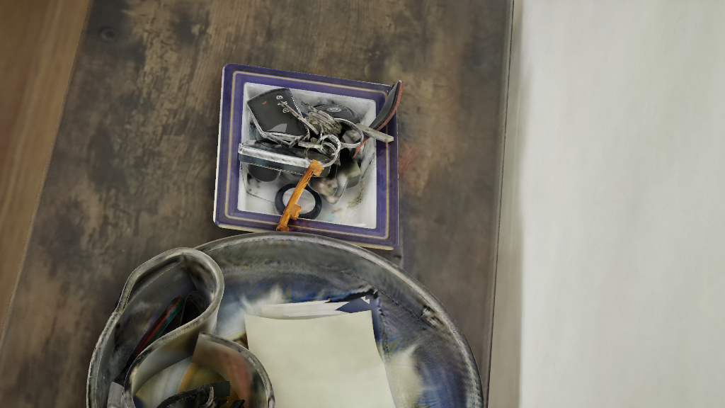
Q: Say whether the car key at (294, 158) sits closer to the lens than the spot at (16, 11) does. True or false?
A: True.
Q: The spot at (476, 361) — depth (cm)?
A: I'd say 138 centimetres.
Q: If you measured straight from the car key at (294, 158) to the spot at (47, 389) with a ruler, what would you get (cm)?
A: Around 26 centimetres.
Q: Is it the case that the spot at (359, 207) is closer to the camera than the spot at (4, 96)? True or false?
A: True.
